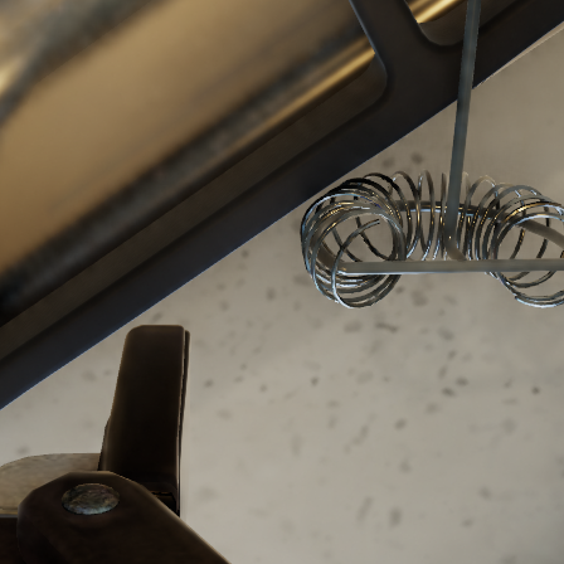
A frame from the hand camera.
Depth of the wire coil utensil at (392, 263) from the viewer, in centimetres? Around 23.8 centimetres.
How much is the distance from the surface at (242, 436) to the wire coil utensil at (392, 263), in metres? ~0.090 metres
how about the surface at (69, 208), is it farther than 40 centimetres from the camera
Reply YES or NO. NO
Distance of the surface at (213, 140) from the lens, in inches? Around 10.8 inches.
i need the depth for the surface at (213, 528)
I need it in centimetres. 32.3 centimetres or so.
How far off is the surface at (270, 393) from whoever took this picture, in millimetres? Approximately 311 millimetres.
